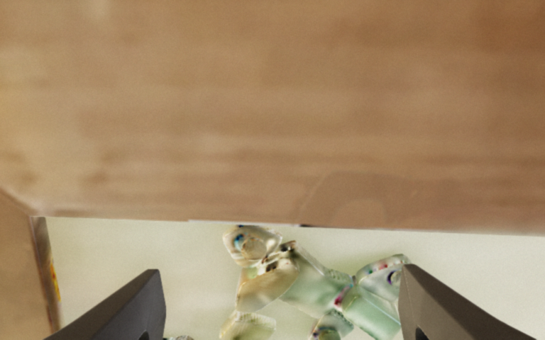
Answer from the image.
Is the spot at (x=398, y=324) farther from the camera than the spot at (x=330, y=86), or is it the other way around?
the spot at (x=398, y=324)
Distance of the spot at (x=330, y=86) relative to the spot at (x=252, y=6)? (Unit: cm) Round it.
about 2 cm
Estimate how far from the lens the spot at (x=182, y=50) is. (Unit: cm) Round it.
about 10 cm
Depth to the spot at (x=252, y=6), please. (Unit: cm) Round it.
about 9 cm
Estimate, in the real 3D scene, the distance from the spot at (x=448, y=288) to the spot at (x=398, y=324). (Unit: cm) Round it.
about 4 cm
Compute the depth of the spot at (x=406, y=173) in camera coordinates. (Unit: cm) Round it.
about 11 cm
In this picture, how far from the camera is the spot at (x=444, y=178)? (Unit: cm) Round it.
about 11 cm
